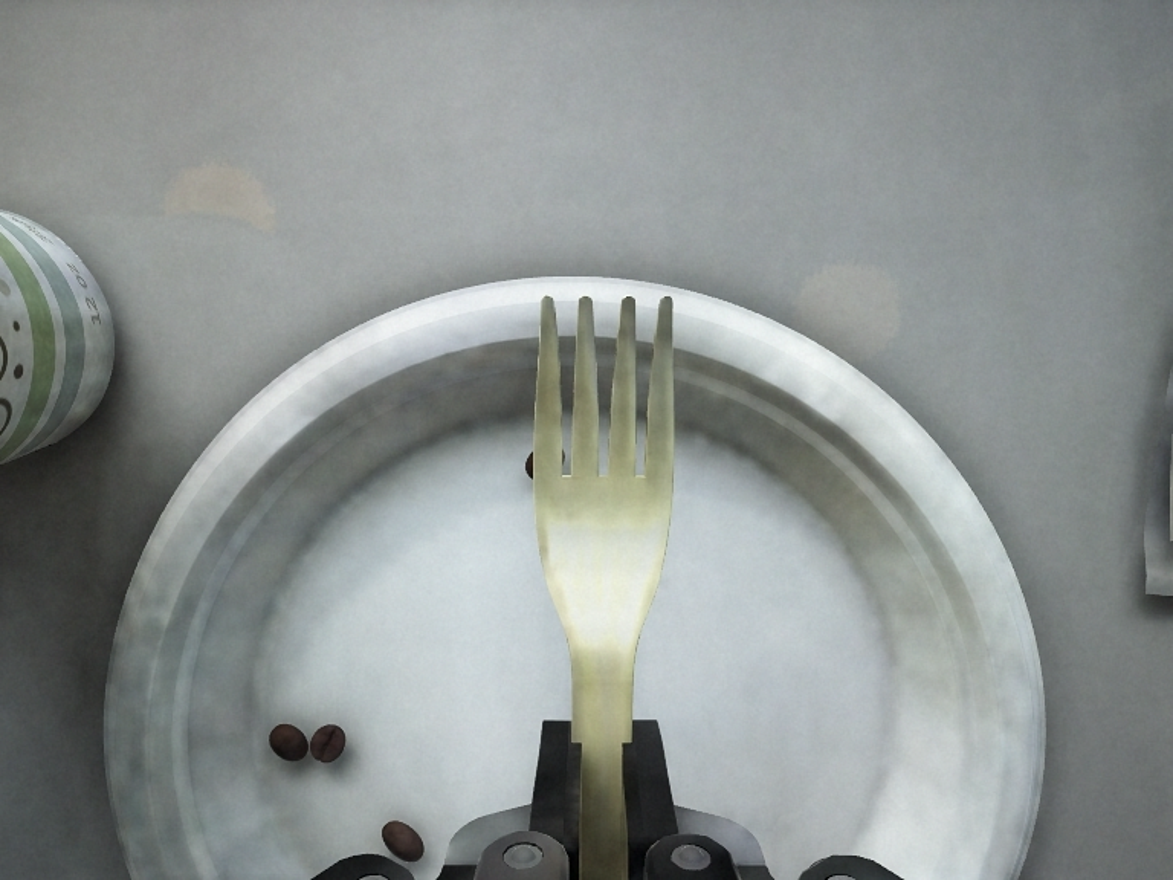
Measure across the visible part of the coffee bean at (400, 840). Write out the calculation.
Actual size: about 1.3 cm
Edges: (385, 825), (419, 859)
Apparent size = sqrt((419 - 385)^2 + (859 - 825)^2) = 48 px
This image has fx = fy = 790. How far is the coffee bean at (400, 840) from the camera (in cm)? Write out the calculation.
Distance from the camera = focal length * actual size / apparent size = 790 * 1.3 / 48 = 21.4 cm
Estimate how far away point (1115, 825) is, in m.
0.21
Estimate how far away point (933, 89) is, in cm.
18.4
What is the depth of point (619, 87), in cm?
18.4
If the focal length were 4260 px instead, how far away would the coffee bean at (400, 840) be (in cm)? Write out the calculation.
Distance from the camera = focal length * actual size / apparent size = 4260 * 1.3 / 48 = 115.4 cm
